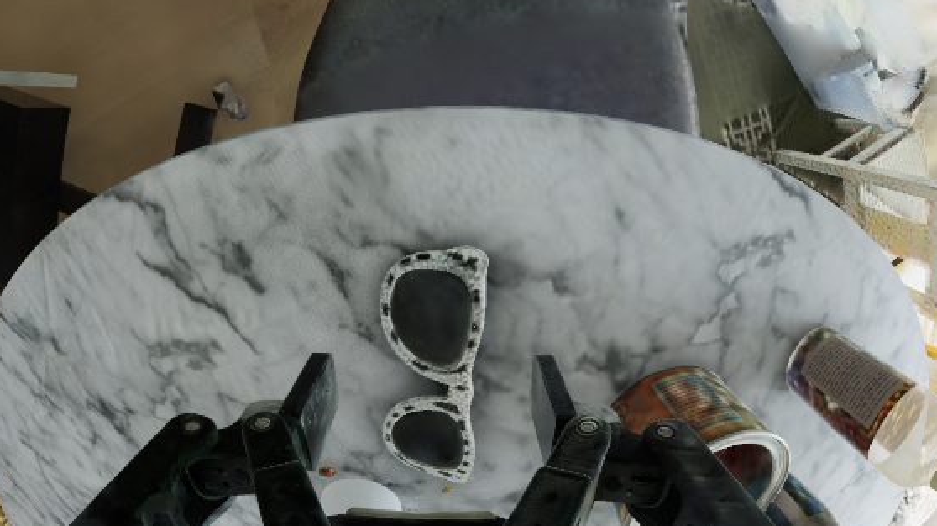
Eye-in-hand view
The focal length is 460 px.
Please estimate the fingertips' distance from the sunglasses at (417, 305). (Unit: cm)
My estimate: 3 cm.
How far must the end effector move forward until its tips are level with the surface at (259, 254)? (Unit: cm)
Around 4 cm to go.
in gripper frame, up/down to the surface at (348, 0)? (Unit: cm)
21 cm up relative to the gripper axis.
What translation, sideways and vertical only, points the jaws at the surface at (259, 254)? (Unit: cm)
Shift it 8 cm to the left and 3 cm up.
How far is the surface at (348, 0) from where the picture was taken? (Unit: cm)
Maybe 45 cm.
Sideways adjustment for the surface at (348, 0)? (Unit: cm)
10 cm to the left or so.
